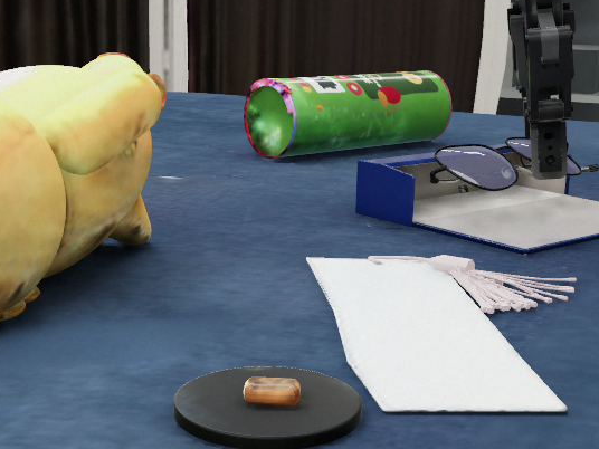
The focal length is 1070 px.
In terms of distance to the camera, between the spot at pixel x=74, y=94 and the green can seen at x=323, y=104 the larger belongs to the green can seen at x=323, y=104.
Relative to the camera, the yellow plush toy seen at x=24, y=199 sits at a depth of 44 centimetres.
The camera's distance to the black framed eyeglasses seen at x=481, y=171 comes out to 67 centimetres.
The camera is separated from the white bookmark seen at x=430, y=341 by 45 centimetres.
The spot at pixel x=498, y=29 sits 175 centimetres from the camera.
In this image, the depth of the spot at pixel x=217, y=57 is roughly 156 centimetres.
